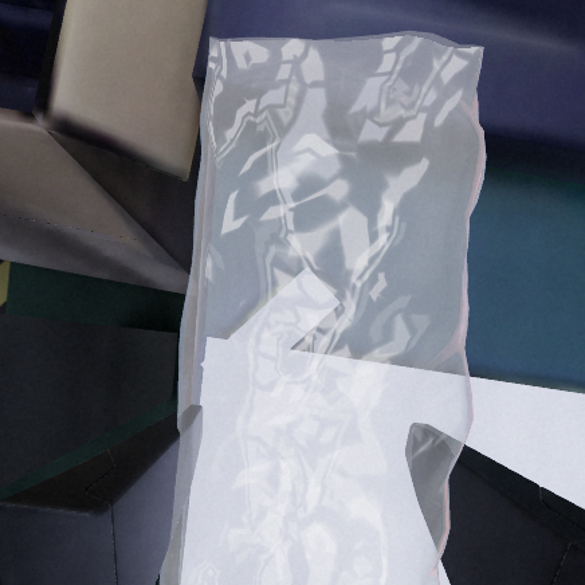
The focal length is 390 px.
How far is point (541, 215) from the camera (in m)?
0.165
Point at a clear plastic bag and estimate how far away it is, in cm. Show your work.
Pixel: (325, 132)
Edges: (178, 391), (473, 417)
Span in the image = √((473 - 178)² + (417 - 391)²) = 296 px
Actual span ≈ 6.2 cm
Distance from the camera = focal length × actual span / span in the image = 390 × 6.2 / 296 = 8.2 cm
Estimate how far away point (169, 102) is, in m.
0.192
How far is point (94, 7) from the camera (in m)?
0.178
